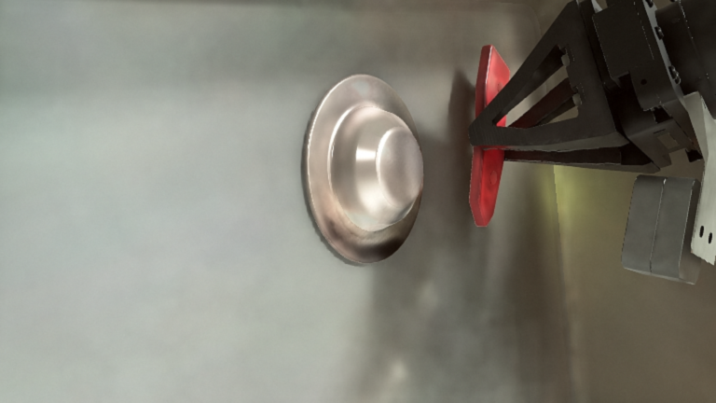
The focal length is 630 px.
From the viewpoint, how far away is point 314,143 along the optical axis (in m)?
0.259

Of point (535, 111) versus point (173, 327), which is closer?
point (173, 327)

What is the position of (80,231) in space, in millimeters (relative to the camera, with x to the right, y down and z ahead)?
(-82, 9, 185)

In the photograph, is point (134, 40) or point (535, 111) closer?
point (134, 40)

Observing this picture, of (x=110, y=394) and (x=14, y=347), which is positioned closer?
(x=14, y=347)

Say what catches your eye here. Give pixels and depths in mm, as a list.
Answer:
- sink strainer [364, 119]: 272 mm

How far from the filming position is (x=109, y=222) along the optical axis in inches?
7.56

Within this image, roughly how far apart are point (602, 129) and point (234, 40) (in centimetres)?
15.8

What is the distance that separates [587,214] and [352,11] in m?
0.260

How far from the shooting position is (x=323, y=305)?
0.876 ft

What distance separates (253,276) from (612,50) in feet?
0.568

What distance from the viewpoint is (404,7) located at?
1.037ft

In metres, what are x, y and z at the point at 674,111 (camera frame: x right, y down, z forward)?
(0.130, -0.037, 0.259)

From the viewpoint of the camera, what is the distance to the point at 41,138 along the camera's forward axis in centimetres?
17.7

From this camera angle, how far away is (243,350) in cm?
23.2

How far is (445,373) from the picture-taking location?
1.122 feet

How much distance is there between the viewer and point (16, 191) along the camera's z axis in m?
0.171

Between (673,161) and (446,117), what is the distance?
17.9 cm
